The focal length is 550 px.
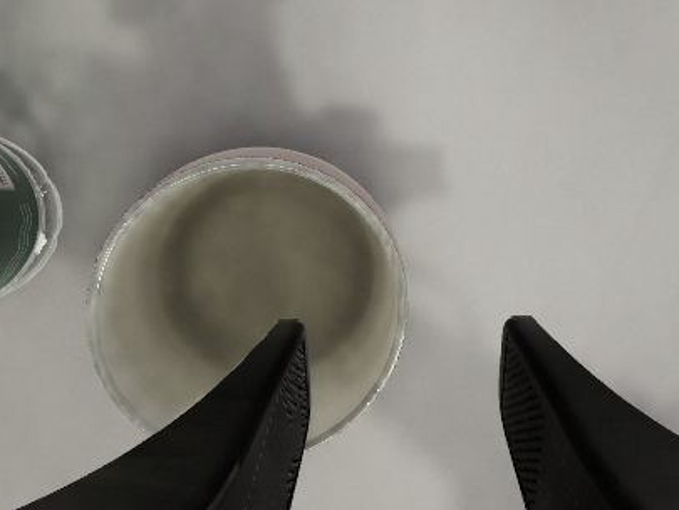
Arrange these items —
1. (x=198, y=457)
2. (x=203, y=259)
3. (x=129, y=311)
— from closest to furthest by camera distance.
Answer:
1. (x=198, y=457)
2. (x=129, y=311)
3. (x=203, y=259)

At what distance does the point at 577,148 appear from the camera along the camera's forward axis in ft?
0.772

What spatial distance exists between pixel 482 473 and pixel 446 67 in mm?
181

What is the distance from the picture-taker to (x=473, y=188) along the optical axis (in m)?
0.234

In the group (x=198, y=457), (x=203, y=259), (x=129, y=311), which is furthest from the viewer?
(x=203, y=259)

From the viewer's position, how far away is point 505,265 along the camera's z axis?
0.781 feet

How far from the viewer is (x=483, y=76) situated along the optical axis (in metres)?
0.229

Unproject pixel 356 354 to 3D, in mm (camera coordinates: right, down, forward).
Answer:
(7, 37, 207)

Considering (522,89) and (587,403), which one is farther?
(522,89)

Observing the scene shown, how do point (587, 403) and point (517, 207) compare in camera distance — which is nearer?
point (587, 403)

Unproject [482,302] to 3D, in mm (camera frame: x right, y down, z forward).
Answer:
(64, 21, 239)

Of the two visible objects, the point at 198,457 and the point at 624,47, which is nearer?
the point at 198,457

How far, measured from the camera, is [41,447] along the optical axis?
0.760ft

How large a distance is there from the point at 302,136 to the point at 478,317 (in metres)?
0.109

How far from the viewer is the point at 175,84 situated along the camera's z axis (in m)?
0.221

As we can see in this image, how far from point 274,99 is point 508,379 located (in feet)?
0.515

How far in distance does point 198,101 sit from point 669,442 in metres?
0.201

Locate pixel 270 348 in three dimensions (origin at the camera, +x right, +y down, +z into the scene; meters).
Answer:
(-0.012, 0.017, 0.105)

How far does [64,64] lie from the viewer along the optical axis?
218 mm

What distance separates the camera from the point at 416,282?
0.236 meters

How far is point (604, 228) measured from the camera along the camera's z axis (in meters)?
0.240

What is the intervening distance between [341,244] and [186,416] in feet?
0.479

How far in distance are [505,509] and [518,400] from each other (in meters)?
0.176
